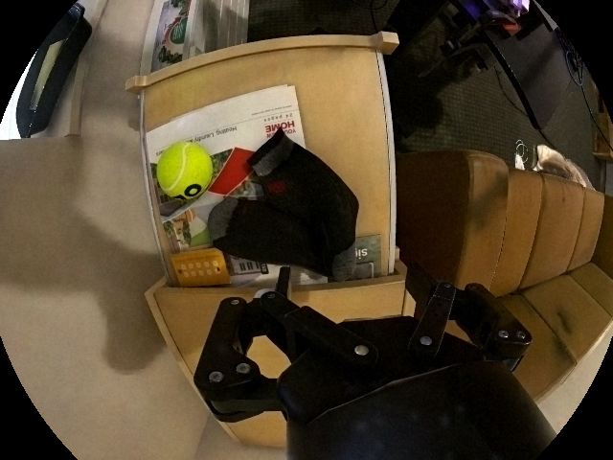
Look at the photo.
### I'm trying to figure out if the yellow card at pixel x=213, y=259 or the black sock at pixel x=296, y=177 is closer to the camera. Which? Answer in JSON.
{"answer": "black sock"}

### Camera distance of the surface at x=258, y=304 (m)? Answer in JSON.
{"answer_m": 0.112}

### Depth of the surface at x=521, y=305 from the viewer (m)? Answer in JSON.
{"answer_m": 0.571}

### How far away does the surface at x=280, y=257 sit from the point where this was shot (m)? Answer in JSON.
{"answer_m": 0.255}

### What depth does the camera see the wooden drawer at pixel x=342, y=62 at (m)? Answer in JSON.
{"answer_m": 0.222}

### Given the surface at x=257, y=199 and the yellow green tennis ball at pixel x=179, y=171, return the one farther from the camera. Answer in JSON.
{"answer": "surface at x=257, y=199"}

